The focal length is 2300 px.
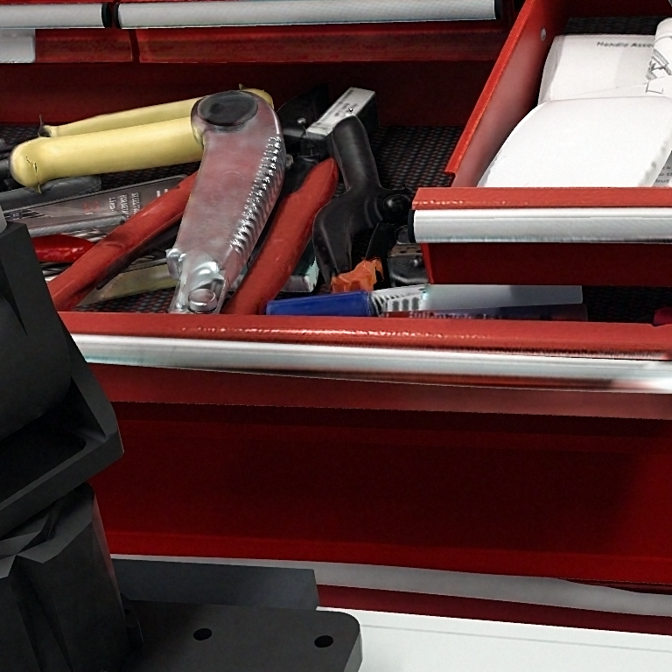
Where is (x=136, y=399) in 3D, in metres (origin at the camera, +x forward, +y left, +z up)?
(0.865, 0.075, -0.024)

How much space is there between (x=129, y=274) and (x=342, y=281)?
93mm

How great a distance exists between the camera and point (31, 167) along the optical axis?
99.5 cm

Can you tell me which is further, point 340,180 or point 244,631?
point 340,180

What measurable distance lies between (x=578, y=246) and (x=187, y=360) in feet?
0.480

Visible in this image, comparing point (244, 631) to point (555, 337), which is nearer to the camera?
point (244, 631)

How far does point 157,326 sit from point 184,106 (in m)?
0.219

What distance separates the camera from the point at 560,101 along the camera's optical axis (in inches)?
34.68

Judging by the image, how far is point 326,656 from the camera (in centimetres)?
70.5

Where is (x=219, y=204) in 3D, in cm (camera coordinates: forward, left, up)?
(90.8, 4.6, 5.2)

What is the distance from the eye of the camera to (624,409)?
80.9 cm

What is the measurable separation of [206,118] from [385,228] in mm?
97

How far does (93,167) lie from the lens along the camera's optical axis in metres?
1.001

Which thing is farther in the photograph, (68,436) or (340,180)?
(340,180)

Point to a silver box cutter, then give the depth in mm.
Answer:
[234, 219], 899 mm

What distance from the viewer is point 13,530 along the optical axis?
67.6 cm

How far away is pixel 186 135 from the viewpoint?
99.7 cm

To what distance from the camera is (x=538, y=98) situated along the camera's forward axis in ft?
3.064
